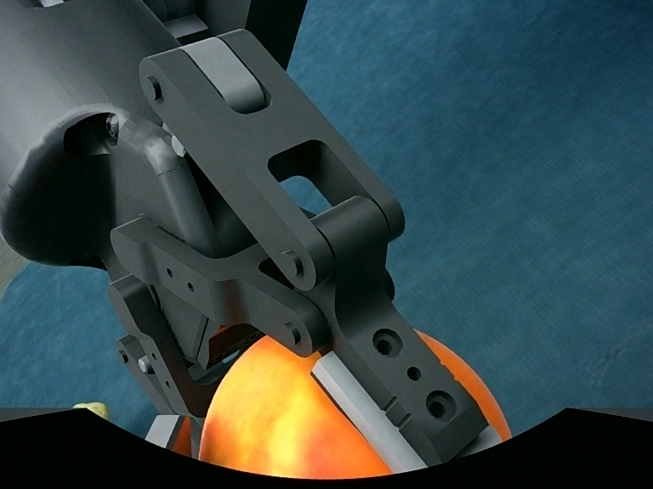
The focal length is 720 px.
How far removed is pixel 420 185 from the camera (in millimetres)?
535

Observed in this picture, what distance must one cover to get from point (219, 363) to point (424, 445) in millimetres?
121

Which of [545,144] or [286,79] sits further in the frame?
[545,144]

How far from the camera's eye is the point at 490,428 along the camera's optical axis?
14.7cm

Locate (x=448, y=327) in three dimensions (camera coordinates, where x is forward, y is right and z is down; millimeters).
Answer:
(456, 77, 53)

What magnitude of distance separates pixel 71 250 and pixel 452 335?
29.0cm

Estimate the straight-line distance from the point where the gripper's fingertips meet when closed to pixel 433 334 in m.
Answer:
0.293

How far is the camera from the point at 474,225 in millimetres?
484

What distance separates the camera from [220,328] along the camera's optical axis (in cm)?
18.0

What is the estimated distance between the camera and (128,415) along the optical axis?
2.031 ft

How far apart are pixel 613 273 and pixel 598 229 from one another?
32mm

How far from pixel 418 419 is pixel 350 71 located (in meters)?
0.565

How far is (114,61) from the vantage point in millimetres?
182

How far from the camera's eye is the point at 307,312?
0.468 ft

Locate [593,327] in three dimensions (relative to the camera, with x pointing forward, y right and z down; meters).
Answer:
(0.396, 0.147, 0.046)

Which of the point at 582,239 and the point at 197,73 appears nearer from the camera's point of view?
the point at 197,73

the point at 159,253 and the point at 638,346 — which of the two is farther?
the point at 638,346

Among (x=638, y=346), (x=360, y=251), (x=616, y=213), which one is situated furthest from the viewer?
(x=616, y=213)

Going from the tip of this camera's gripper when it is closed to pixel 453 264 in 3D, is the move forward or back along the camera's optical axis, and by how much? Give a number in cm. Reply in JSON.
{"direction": "forward", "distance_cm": 30.5}

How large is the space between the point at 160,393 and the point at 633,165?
1.059 feet

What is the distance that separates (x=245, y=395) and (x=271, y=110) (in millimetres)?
62

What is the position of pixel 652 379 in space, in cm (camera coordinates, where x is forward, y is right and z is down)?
(36.2, 16.4, 6.8)

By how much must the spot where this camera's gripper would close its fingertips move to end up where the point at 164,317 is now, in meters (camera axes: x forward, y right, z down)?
(0.029, -0.057, -0.027)

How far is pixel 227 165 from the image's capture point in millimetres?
138

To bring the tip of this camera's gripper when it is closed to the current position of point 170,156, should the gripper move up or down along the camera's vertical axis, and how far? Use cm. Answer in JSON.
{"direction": "up", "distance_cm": 6.7}

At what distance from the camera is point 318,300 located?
143 millimetres

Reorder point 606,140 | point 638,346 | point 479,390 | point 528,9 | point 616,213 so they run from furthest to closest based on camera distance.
point 528,9, point 606,140, point 616,213, point 638,346, point 479,390
